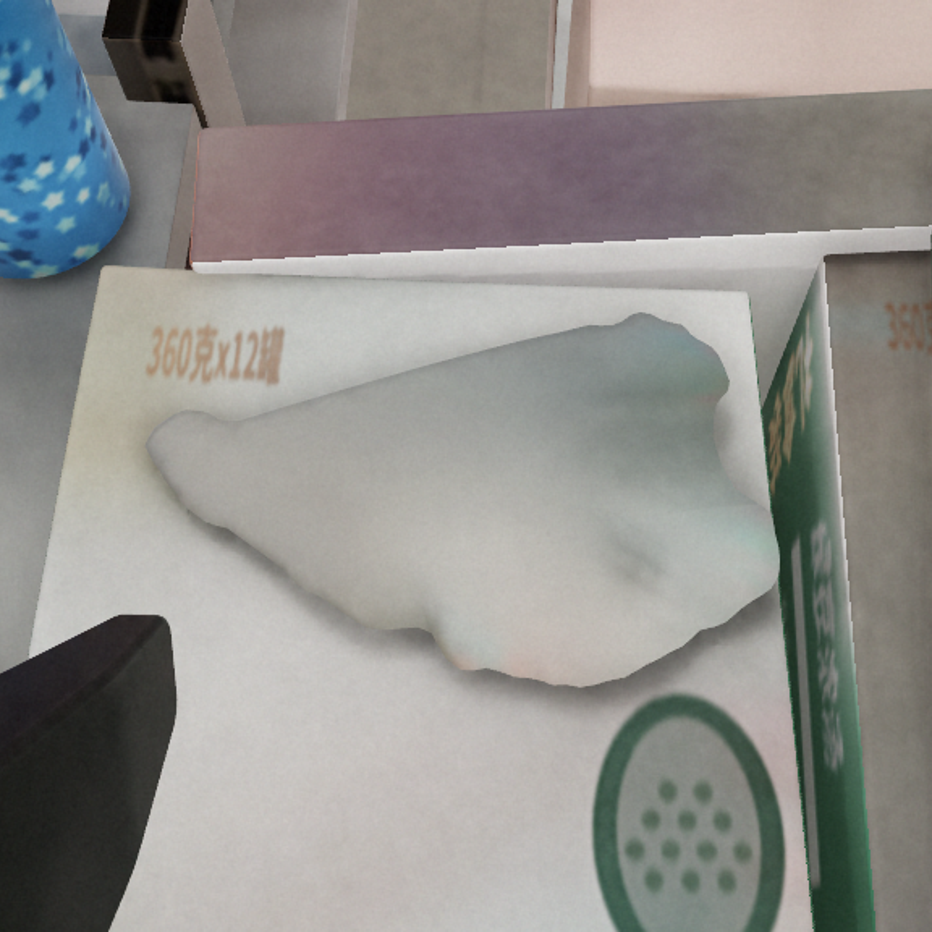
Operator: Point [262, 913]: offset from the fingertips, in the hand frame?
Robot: I'd say 3.0 in to the left, 5.9 in down and 5.6 in forward.
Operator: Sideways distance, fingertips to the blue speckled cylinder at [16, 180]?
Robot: About 6.5 in to the left, I think.
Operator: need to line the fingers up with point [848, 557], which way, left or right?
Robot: The answer is right.
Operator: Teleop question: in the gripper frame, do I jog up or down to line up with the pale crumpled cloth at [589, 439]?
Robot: For pointing at the pale crumpled cloth at [589, 439], the required vertical shift in the tool frame is down.
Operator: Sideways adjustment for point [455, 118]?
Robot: Something like 1.3 in to the left.
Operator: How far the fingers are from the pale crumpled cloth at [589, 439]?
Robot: It's 8.4 in.
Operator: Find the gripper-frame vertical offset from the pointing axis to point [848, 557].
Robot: The up/down offset of point [848, 557] from the tool axis, in the gripper's frame, is 3.7 in down.
